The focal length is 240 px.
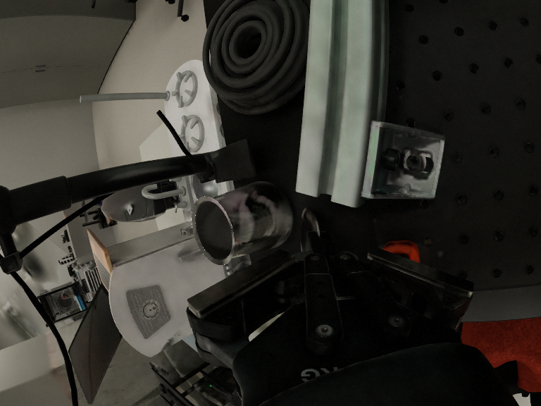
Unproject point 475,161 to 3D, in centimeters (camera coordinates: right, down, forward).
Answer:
(12.0, -2.4, 10.7)

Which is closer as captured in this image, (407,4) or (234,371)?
(234,371)

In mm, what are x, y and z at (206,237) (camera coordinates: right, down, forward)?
(-54, 29, 201)

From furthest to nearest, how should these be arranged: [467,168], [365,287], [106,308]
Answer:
[106,308] > [467,168] > [365,287]

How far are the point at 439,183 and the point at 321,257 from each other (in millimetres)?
86

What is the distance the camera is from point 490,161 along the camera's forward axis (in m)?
0.100

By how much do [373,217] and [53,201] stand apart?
0.742ft

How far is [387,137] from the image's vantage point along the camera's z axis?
12.0cm

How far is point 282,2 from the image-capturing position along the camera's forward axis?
140 millimetres

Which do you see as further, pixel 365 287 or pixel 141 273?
pixel 141 273

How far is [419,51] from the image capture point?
11.1 cm

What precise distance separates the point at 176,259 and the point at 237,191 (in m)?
0.471

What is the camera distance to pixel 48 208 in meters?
0.124

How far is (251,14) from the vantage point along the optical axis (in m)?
0.160

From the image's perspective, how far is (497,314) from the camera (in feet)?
0.368

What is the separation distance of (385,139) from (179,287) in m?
0.605

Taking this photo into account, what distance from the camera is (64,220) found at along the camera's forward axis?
13.7 centimetres
